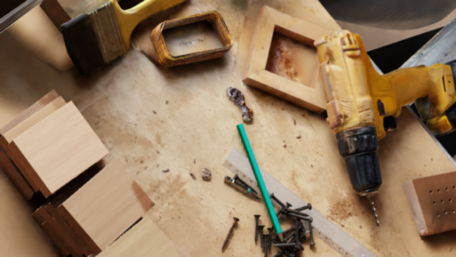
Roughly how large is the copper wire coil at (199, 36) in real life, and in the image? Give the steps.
Real size ~ 9.1 cm
Edge pixels: (153, 47), (228, 30)
Size in the image = sqrt((228 - 153)**2 + (47 - 30)**2) = 77 px
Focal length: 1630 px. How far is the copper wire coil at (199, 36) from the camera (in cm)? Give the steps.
Distance = focal length * real size / size in the image = 1630 * 9.1 / 77 = 192.6 cm
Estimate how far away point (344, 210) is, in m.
1.891
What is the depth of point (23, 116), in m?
1.697
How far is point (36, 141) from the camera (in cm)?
165.3
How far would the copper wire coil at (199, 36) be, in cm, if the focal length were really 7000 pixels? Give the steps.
Distance = focal length * real size / size in the image = 7000 * 9.1 / 77 = 827.3 cm
